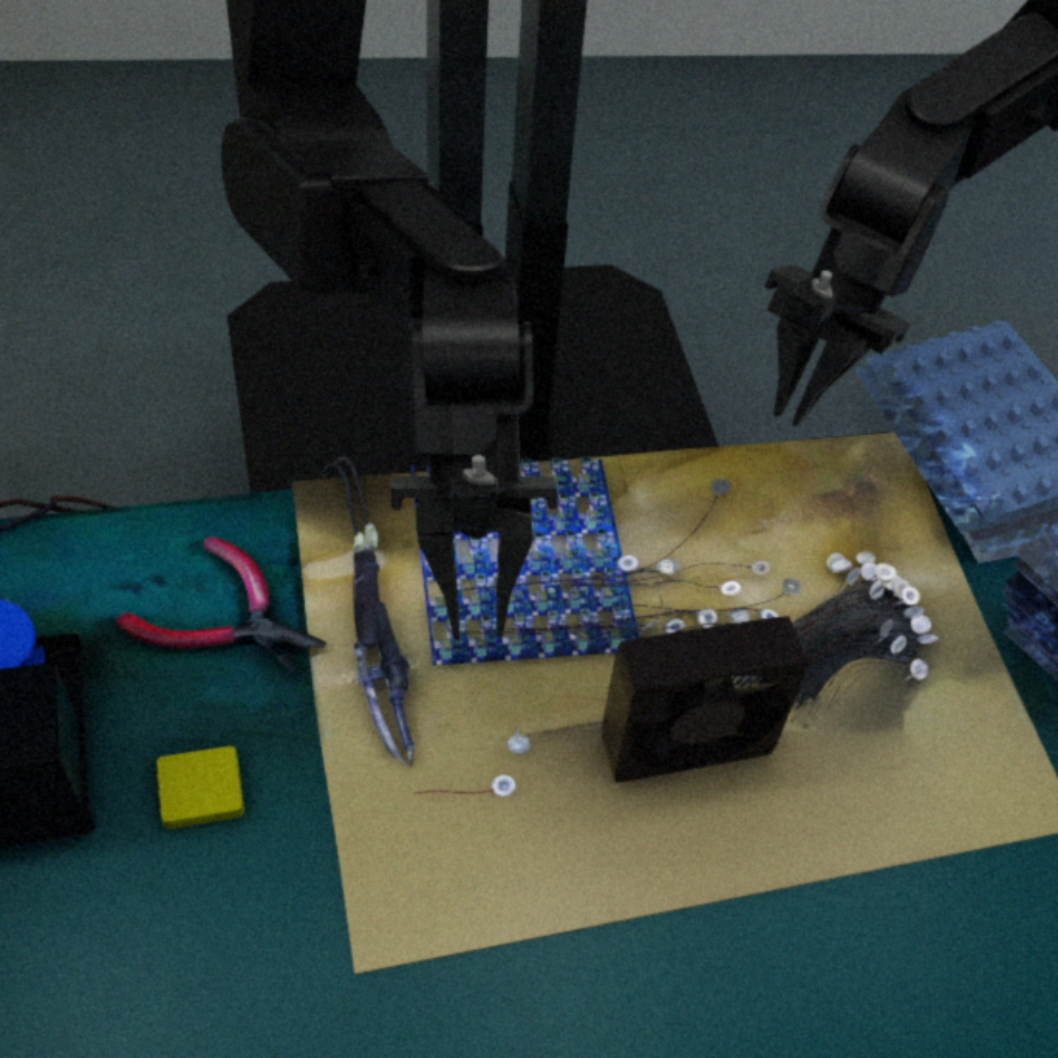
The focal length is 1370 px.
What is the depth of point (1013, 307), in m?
2.508
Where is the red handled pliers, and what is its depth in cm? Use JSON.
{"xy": [255, 590], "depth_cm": 98.2}
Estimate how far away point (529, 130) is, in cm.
140.9
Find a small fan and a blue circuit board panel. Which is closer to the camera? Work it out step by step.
Small fan: at (665, 703), depth ≈ 90.6 cm
Blue circuit board panel: at (557, 639), depth ≈ 100.9 cm
Compare the depths: 90.6 < 100.9
Closer to the camera: small fan
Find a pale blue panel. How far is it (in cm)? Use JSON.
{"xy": [945, 382], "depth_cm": 117.1}
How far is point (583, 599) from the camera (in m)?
1.034
